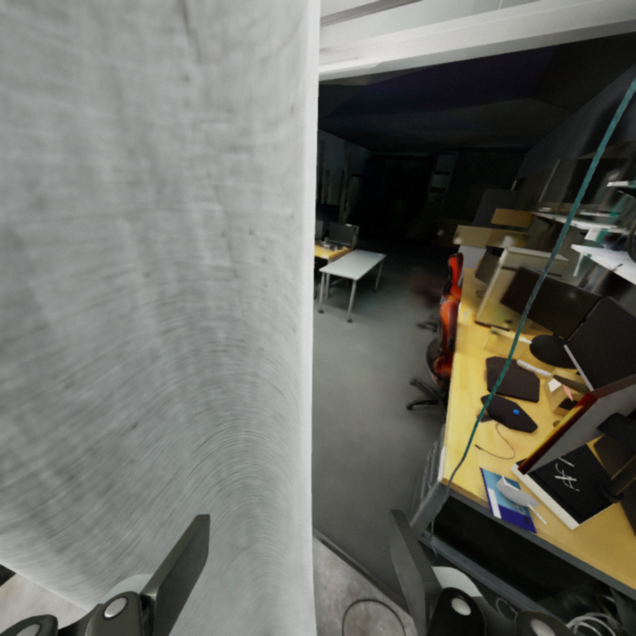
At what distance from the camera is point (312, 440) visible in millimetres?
1878

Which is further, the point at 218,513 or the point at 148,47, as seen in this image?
the point at 218,513

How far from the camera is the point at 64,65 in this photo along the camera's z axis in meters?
0.068

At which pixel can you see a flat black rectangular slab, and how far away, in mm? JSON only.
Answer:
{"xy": [548, 493], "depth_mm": 885}

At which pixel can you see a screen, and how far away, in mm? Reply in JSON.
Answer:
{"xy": [604, 403], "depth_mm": 634}

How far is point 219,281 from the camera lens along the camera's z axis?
0.388ft

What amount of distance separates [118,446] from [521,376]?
2022 mm

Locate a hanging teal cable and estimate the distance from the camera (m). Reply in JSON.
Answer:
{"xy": [630, 91], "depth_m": 0.276}

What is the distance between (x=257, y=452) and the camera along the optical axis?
0.188 meters

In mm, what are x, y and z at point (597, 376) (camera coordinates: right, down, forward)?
(1359, 284, 1123)

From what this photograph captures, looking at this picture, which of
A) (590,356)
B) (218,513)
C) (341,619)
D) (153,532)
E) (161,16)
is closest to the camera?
(161,16)

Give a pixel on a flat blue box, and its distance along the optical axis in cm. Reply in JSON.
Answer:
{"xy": [508, 507], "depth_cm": 87.9}

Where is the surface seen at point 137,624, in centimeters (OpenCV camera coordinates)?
(-4.9, 8.3, 6.3)

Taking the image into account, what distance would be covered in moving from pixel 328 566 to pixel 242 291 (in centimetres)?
179.4

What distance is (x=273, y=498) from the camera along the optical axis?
0.705ft

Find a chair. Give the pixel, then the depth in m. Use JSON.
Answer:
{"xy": [440, 360], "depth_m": 1.832}

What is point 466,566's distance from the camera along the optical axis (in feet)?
3.681

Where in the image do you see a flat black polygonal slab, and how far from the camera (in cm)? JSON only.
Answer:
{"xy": [505, 409], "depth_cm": 126.5}

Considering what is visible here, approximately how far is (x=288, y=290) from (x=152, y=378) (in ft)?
0.290

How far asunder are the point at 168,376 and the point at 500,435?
4.991 feet

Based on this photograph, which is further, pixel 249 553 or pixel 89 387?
pixel 249 553

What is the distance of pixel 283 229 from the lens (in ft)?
0.283

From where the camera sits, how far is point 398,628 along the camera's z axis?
3.609 ft
